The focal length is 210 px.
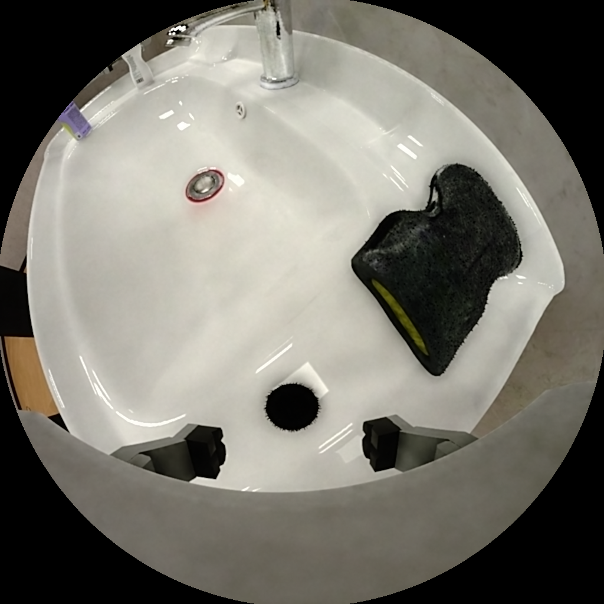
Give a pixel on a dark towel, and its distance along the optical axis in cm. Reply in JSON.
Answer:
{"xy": [475, 235], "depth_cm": 10.9}

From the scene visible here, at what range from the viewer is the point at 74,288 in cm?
13.2

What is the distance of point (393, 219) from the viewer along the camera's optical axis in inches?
4.95

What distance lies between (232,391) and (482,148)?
278 millimetres

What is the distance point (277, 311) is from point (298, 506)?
0.487 ft

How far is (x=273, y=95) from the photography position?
169 mm

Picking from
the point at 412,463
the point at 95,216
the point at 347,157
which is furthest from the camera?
the point at 95,216

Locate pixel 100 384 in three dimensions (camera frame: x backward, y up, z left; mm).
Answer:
(-117, -74, 182)

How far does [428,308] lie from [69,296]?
327mm

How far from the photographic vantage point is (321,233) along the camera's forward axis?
0.205 meters

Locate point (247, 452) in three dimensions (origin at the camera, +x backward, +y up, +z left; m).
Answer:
(-0.120, -0.107, 0.039)

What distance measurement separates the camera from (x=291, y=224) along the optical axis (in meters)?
0.242

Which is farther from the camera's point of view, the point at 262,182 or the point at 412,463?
the point at 262,182

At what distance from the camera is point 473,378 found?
11.0 cm

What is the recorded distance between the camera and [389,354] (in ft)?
0.446

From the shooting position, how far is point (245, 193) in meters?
0.273

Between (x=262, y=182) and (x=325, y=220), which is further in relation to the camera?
(x=262, y=182)

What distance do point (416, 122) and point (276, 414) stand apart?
269 millimetres
